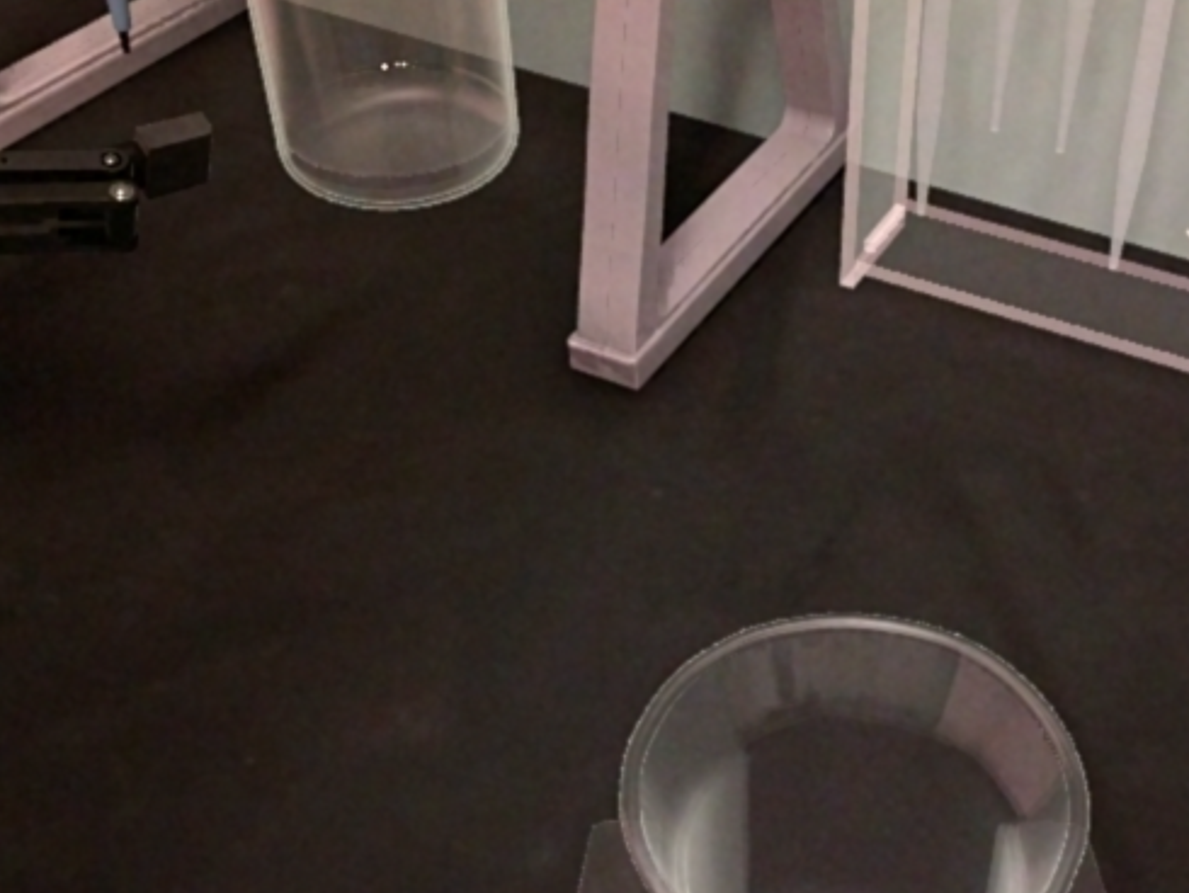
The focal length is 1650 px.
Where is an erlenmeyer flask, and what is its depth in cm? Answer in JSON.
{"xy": [901, 799], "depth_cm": 18.7}
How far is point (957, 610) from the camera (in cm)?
45.7
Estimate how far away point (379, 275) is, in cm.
56.8
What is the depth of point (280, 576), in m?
0.457
